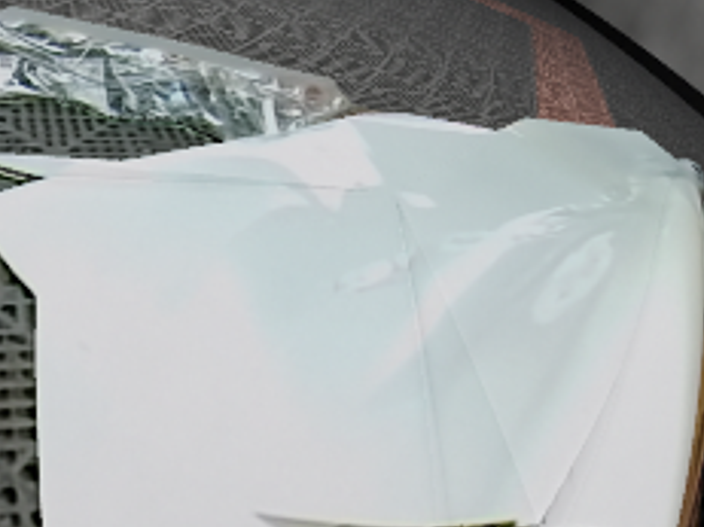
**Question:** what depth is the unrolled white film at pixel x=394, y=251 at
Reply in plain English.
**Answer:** The distance between the lens and the unrolled white film at pixel x=394, y=251 is 101.1 cm.

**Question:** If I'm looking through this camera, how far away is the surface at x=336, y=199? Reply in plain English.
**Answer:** The distance between the lens and the surface at x=336, y=199 is 112.0 cm.

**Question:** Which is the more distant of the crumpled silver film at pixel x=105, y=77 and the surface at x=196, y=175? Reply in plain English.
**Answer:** Between the crumpled silver film at pixel x=105, y=77 and the surface at x=196, y=175, the one lying at greater depth is the crumpled silver film at pixel x=105, y=77.

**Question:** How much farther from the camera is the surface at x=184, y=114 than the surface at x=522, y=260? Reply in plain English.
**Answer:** The range offset of the surface at x=184, y=114 beyond the surface at x=522, y=260 is 38.0 cm.

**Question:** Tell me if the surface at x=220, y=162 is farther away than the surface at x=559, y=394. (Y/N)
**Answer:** Y

